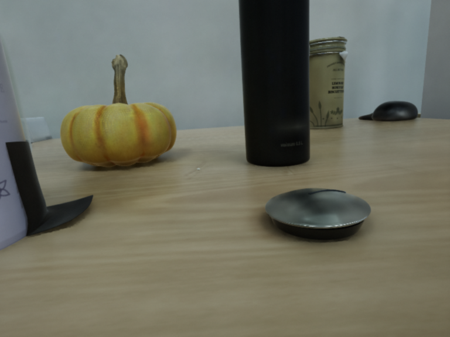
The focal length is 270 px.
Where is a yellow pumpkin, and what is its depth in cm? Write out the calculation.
Location: (115, 133)
Opposite edges: (73, 160), (142, 102)
Apparent span = √((142 − 73)² + (160 − 102)²) = 90 px
Real span ≈ 9.5 cm
Depth = focal length × real span ÷ apparent span = 270 × 9.5 ÷ 90 = 28.5 cm
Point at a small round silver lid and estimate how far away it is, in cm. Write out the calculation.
Location: (309, 216)
Opposite edges: (267, 213), (369, 213)
Apparent span = 369 − 267 = 102 px
Real span ≈ 4.4 cm
Depth = focal length × real span ÷ apparent span = 270 × 4.4 ÷ 102 = 11.6 cm
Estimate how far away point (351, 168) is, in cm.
23.2
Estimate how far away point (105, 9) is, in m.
0.74
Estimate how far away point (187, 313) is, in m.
0.08
